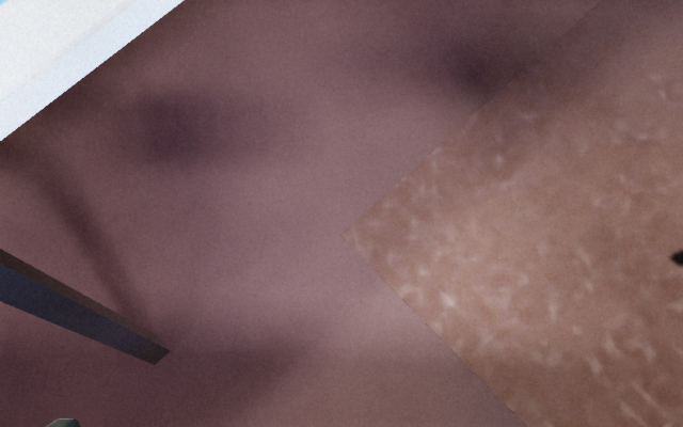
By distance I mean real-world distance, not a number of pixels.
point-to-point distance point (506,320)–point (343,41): 21.0in
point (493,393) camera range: 39.1in
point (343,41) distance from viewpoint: 46.9in
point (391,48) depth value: 46.6in
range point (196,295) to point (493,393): 18.0in
